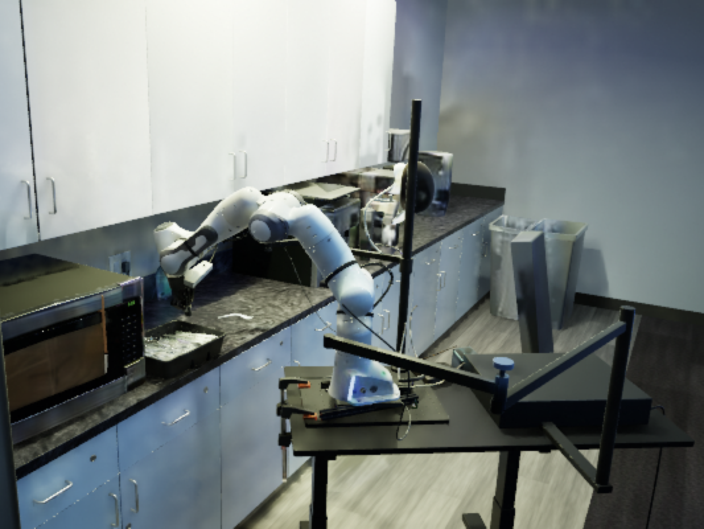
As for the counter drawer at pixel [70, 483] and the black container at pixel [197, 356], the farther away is the black container.
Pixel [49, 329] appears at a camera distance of 1.73m.
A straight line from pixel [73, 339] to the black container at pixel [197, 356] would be 0.50m long.
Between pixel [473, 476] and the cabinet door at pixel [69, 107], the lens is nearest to the cabinet door at pixel [69, 107].
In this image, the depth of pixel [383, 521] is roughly 2.76m.
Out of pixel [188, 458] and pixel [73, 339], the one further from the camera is pixel [188, 458].
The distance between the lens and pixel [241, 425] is 2.54m.
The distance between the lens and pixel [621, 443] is 2.02m.
